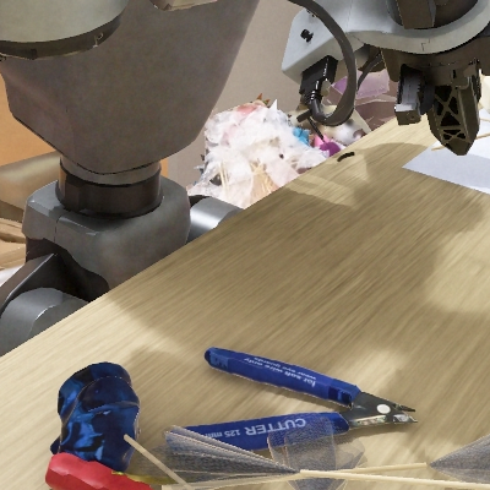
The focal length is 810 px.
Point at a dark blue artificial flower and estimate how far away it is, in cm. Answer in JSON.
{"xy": [105, 430], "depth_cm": 41.4}
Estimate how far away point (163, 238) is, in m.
0.721
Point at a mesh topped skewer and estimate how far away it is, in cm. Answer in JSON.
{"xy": [174, 463], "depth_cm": 38.4}
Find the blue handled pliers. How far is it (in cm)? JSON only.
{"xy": [284, 373], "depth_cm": 48.5}
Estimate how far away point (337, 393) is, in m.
0.474
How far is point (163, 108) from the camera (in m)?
0.612
